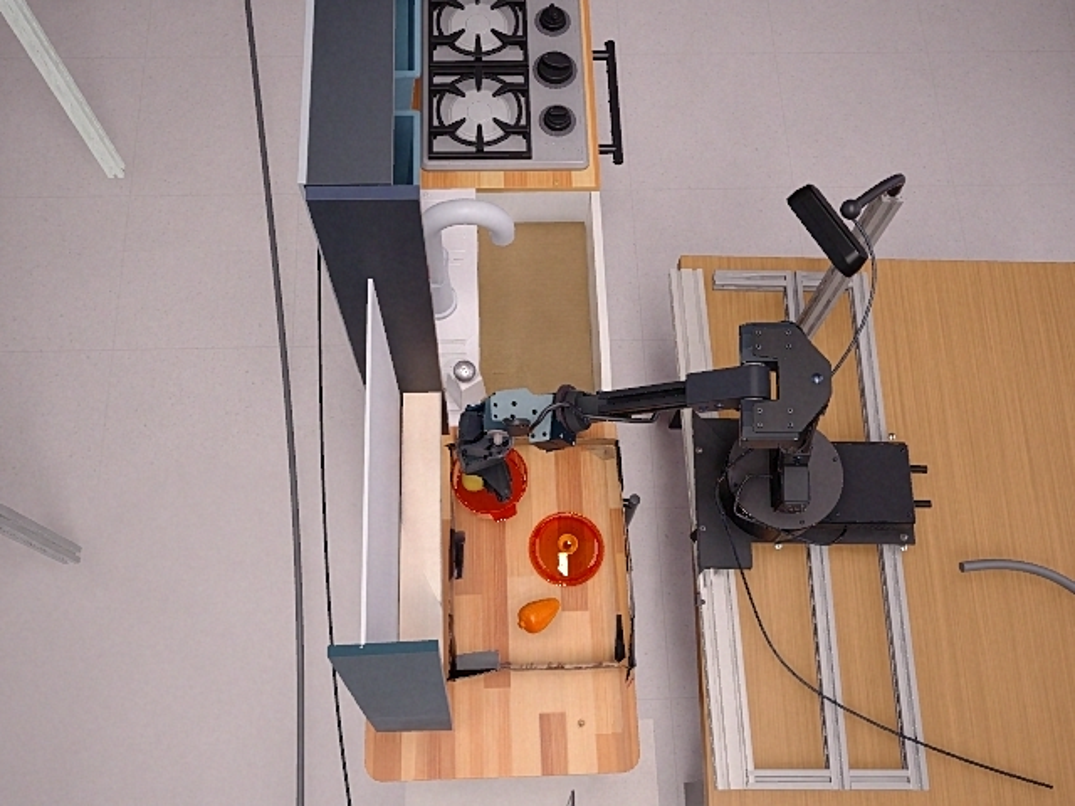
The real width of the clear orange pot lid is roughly 8 cm.
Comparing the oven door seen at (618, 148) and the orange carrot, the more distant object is the oven door.
